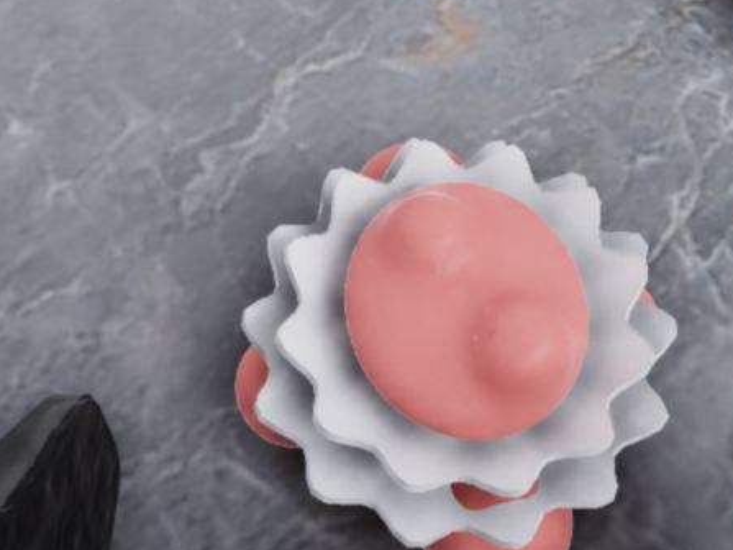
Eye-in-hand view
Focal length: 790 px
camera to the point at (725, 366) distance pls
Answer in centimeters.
Approximately 12.7 centimeters
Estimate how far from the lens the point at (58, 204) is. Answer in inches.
Approximately 5.5 inches
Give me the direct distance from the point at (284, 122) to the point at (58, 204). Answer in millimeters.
Approximately 42 millimeters
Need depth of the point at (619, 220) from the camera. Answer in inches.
Approximately 5.4 inches
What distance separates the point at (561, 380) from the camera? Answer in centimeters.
Approximately 8.4 centimeters
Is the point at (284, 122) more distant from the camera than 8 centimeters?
Yes
